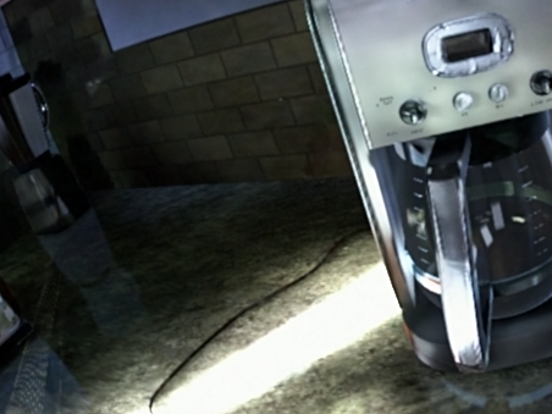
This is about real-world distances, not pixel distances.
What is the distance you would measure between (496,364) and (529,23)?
0.927 ft

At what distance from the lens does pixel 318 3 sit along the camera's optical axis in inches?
12.81

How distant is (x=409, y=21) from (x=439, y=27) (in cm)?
1.8

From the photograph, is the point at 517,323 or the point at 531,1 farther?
the point at 517,323

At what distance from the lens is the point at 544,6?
26.6 centimetres

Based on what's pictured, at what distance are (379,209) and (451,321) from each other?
0.354 feet

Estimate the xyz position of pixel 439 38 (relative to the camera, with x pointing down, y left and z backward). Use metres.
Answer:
(-0.101, -0.096, -0.288)

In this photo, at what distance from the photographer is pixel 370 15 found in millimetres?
290

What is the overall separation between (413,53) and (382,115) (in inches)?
1.78

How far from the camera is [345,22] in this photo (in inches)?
11.63

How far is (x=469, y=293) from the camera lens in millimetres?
318

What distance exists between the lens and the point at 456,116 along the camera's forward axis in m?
0.313

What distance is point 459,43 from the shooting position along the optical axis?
0.938 ft

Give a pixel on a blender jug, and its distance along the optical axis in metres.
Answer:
(23, 144), 0.982 metres

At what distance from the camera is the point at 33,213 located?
1.048 meters

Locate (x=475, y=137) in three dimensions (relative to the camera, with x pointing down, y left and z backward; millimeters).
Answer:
(-47, -136, -334)
